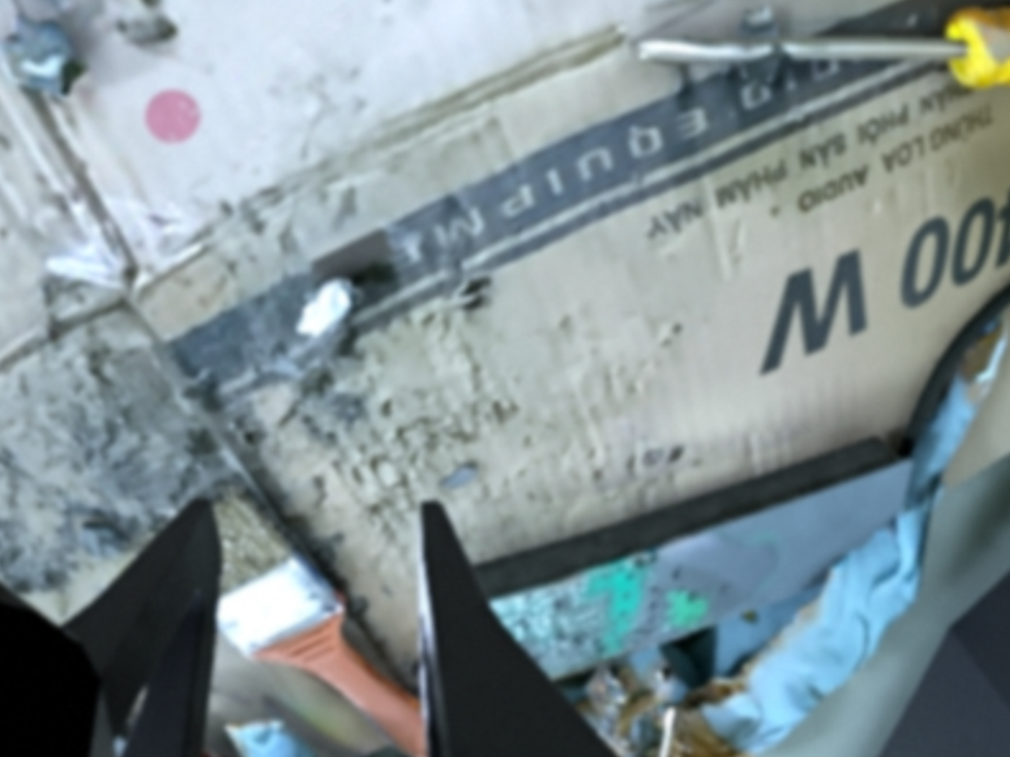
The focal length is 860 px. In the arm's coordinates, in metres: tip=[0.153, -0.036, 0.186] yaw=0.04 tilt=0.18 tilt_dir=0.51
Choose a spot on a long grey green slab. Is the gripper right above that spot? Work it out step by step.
Long grey green slab: pixel (683, 551)
Where the gripper would land: (292, 274)
Gap right in the picture ≈ 0.113 m
Gap up in the picture ≈ -0.095 m
Picture right, in the arm's axes = (cos(yaw), sin(yaw)) = (cos(0.04), sin(0.04)) = (0.999, 0.040)
Picture up, in the arm's axes = (-sin(yaw), cos(yaw)) = (-0.040, 0.999)
Move = gap right × picture right + gap up × picture up = 0.113 × (0.999, 0.040) + (-0.095) × (-0.040, 0.999) = (0.117, -0.090) m
Target = tip + move = (0.153, -0.036) + (0.117, -0.090) = (0.270, -0.126) m
Distance to move = √(0.117² + (-0.090)²) = 0.148 m
Lined up (within 0.02 m)? 0.148 ≥ 0.02, so no
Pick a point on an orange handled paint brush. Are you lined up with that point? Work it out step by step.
Orange handled paint brush: pixel (254, 620)
Where the gripper would land: (292, 274)
Gap right in the picture ≈ -0.023 m
Gap up in the picture ≈ -0.114 m
Picture right, in the arm's axes = (cos(yaw), sin(yaw)) = (cos(0.04), sin(0.04)) = (0.999, 0.040)
Picture up, in the arm's axes = (-sin(yaw), cos(yaw)) = (-0.040, 0.999)
Move = gap right × picture right + gap up × picture up = -0.023 × (0.999, 0.040) + (-0.114) × (-0.040, 0.999) = (-0.018, -0.115) m
Target = tip + move = (0.153, -0.036) + (-0.018, -0.115) = (0.135, -0.151) m
Distance to move = √((-0.018)² + (-0.115)²) = 0.116 m
Lined up (within 0.02 m)? 0.116 ≥ 0.02, so no
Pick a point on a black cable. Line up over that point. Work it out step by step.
Black cable: pixel (939, 372)
Where the gripper would land: (292, 274)
Gap right in the picture ≈ 0.215 m
Gap up in the picture ≈ -0.050 m
Picture right, in the arm's axes = (cos(yaw), sin(yaw)) = (cos(0.04), sin(0.04)) = (0.999, 0.040)
Picture up, in the arm's axes = (-sin(yaw), cos(yaw)) = (-0.040, 0.999)
Move = gap right × picture right + gap up × picture up = 0.215 × (0.999, 0.040) + (-0.050) × (-0.040, 0.999) = (0.217, -0.041) m
Target = tip + move = (0.153, -0.036) + (0.217, -0.041) = (0.370, -0.077) m
Distance to move = √(0.217² + (-0.041)²) = 0.221 m
Lined up before the move (within 0.02 m)? 0.221 ≥ 0.02, so no
